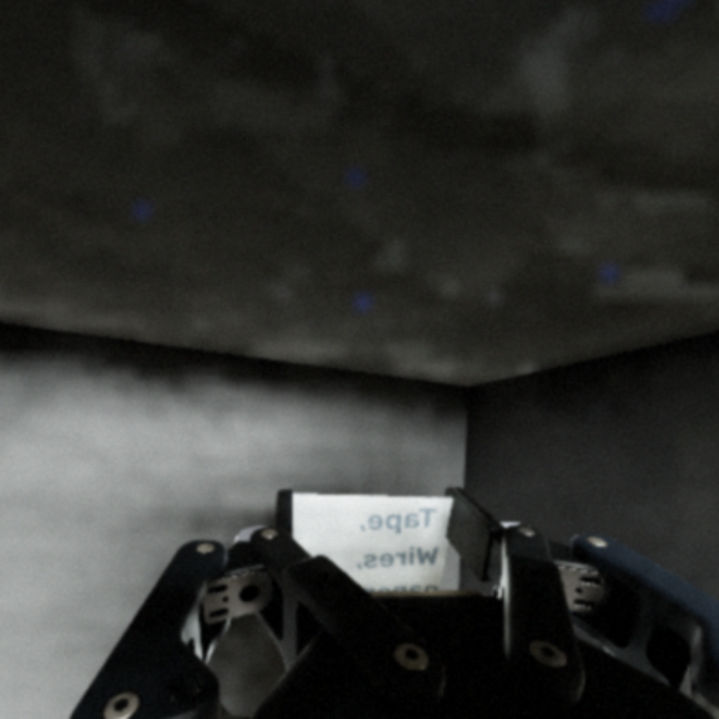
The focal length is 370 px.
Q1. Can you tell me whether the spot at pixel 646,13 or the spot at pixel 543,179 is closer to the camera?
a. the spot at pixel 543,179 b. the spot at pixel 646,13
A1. b

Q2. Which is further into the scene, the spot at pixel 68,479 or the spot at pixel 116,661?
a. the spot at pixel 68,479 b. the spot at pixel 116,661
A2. a

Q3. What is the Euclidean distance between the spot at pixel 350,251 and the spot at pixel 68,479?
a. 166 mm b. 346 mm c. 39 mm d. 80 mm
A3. a

